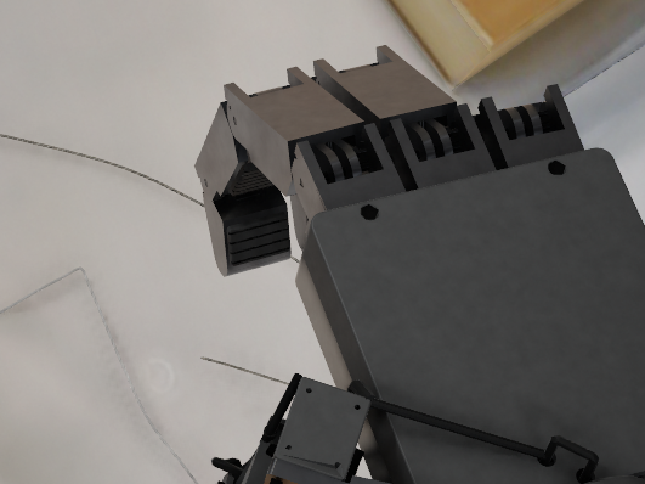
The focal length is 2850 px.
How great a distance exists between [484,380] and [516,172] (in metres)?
0.070

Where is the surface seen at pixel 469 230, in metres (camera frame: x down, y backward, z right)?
(-0.003, -0.817, 0.042)

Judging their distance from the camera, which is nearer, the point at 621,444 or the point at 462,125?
the point at 621,444

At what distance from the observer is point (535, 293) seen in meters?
0.810

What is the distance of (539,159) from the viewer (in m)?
0.835

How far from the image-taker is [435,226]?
0.816m

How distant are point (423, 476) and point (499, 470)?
0.022 metres

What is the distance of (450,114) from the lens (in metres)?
0.851

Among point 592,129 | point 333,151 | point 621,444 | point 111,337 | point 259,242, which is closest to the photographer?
point 621,444

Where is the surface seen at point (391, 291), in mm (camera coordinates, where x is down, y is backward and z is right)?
(14, -803, 19)

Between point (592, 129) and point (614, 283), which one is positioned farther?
point (592, 129)

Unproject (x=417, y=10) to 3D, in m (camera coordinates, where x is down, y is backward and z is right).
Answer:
(-0.092, -1.140, 0.038)

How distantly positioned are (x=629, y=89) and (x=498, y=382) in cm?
40.2

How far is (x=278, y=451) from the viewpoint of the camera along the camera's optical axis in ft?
2.507

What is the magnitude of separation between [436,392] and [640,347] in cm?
6.2

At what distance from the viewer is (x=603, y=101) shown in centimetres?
116.9

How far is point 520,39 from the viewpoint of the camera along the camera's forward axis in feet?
3.791

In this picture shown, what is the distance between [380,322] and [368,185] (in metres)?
0.046

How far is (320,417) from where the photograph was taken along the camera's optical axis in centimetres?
77.1

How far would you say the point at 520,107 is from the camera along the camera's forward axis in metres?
0.853

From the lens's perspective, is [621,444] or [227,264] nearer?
[621,444]

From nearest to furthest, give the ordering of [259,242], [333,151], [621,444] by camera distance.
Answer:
[621,444]
[333,151]
[259,242]

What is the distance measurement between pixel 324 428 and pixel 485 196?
0.096 metres
